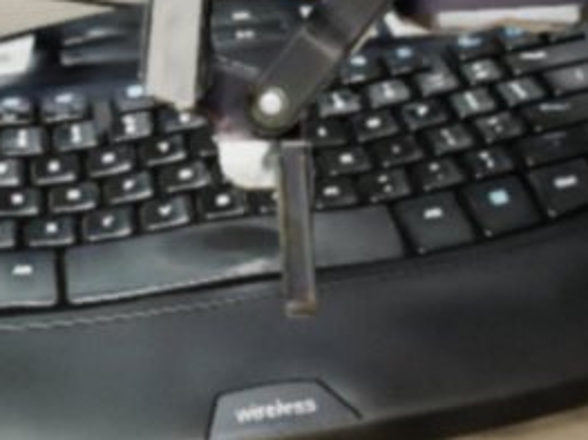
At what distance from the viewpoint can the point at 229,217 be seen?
660 mm

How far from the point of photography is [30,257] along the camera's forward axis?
0.65m

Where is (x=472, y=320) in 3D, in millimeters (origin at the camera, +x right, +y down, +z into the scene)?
(57, 32, 621)

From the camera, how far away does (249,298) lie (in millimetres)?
628

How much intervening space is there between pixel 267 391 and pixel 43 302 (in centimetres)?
8.3

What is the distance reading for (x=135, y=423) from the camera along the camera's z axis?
0.59 metres

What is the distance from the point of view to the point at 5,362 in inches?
24.16

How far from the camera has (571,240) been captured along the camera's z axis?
25.68 inches

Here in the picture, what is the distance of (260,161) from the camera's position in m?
0.41

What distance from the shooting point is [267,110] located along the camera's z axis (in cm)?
40.7

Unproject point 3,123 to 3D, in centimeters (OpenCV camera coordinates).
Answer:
(-10.3, -3.4, 71.5)

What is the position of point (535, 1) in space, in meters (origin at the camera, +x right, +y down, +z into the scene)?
(0.051, -0.046, 0.409)

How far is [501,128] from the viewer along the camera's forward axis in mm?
699

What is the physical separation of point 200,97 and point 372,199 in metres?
0.27
